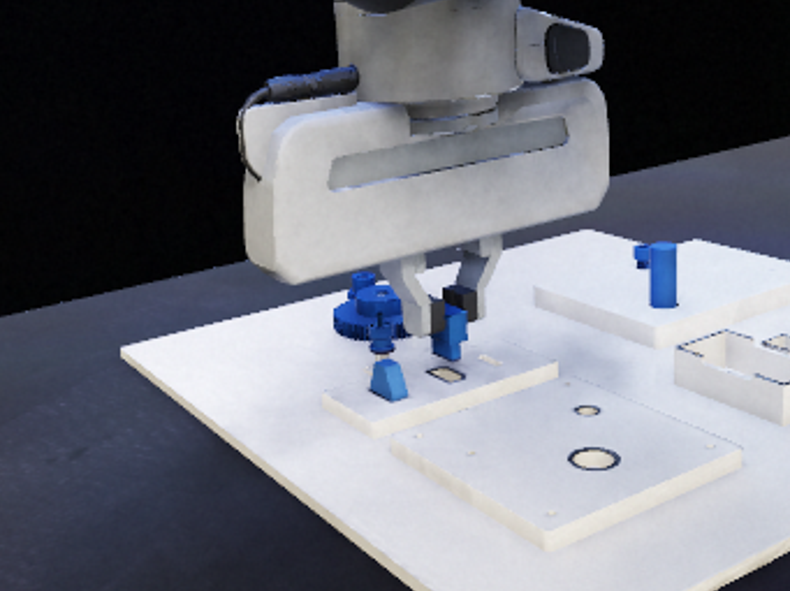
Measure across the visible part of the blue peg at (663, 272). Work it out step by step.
Real size ≈ 3.8 cm
Opposite edges: (663, 243), (663, 307)
Size in pixels = 307 - 243 = 64 px
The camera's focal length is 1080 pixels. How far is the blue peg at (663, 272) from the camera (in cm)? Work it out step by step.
Distance = focal length × real size / size in pixels = 1080 × 3.8 / 64 = 64.1 cm
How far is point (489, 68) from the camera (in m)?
0.488
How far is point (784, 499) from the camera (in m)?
0.436
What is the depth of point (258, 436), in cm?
52.6
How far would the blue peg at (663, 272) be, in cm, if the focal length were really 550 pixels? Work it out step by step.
Distance = focal length × real size / size in pixels = 550 × 3.8 / 64 = 32.7 cm
